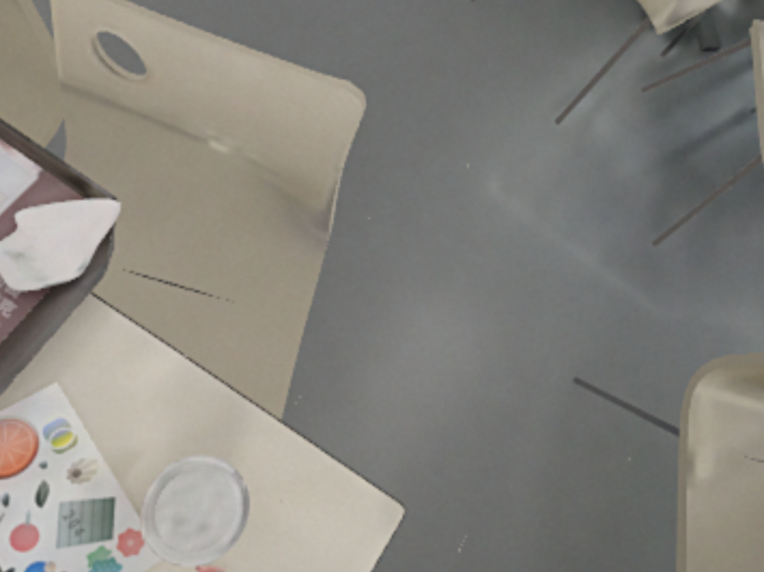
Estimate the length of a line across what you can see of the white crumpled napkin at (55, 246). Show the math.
True size ≈ 8.5 cm
Edge pixels: (47, 204), (63, 283)
Apparent size = √((63 − 47)² + (283 − 204)²) = 81 px
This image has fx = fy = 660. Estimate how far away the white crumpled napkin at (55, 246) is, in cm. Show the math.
Distance from the camera = focal length × true size / apparent size = 660 × 8.5 / 81 = 69.3 cm
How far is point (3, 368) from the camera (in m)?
0.64
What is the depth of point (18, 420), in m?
0.65
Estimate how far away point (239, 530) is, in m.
0.57
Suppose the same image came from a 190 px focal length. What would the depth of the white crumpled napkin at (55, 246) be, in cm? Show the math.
Distance from the camera = focal length × true size / apparent size = 190 × 8.5 / 81 = 19.9 cm
